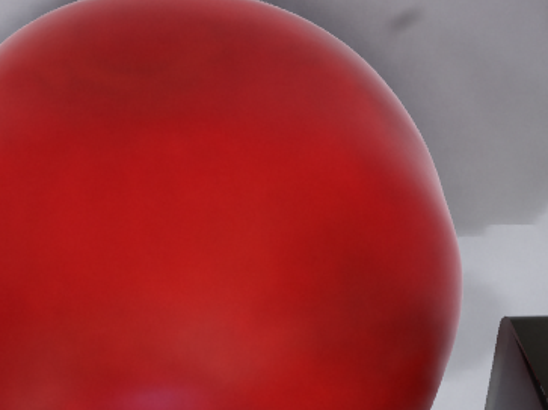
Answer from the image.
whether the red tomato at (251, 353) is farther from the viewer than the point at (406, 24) Nope.
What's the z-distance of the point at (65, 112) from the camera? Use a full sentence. The range from the camera to the point at (65, 112) is 12.8 centimetres.
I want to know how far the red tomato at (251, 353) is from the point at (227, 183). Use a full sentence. The real-world distance between the red tomato at (251, 353) and the point at (227, 183) is approximately 1.9 centimetres.
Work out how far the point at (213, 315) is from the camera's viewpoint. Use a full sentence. From the lens, the point at (213, 315) is about 12.1 centimetres away.
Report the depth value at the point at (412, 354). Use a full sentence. From the lens, the point at (412, 354) is about 13.3 centimetres away.
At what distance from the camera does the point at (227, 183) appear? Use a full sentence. The z-distance from the camera to the point at (227, 183) is 12.4 centimetres.
